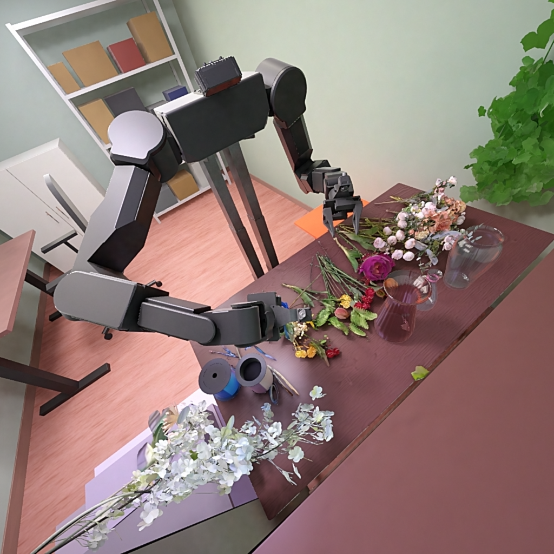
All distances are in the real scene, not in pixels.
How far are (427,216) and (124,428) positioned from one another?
2.002 meters

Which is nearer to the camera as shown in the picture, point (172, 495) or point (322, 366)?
point (172, 495)

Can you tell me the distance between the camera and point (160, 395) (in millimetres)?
1519

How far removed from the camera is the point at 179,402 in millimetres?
1464

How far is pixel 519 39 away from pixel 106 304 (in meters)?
1.387

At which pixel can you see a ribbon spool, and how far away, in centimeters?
[257, 370], 62.3 centimeters

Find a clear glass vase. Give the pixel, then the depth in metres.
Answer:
(481,256), 0.579 metres

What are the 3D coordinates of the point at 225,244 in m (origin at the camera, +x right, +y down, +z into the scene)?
(-0.539, -0.339, 2.383)

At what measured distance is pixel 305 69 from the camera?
144.6 centimetres

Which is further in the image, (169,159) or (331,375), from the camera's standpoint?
(331,375)

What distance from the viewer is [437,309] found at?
69.1cm

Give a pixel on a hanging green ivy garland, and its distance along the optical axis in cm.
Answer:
(497, 173), 88.2 cm

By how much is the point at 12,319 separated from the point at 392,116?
2.270 metres

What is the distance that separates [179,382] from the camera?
5.075ft

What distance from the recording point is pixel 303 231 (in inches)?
87.99

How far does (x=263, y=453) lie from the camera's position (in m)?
0.417

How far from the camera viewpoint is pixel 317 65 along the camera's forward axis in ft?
4.479

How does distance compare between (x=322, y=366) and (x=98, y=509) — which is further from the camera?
(x=98, y=509)

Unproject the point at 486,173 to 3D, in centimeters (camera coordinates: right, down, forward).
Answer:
(80.9, -39.9, 87.4)

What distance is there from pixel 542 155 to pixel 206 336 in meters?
1.188

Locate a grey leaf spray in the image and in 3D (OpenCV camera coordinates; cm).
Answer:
[447,235], at (52.4, -12.7, 69.6)
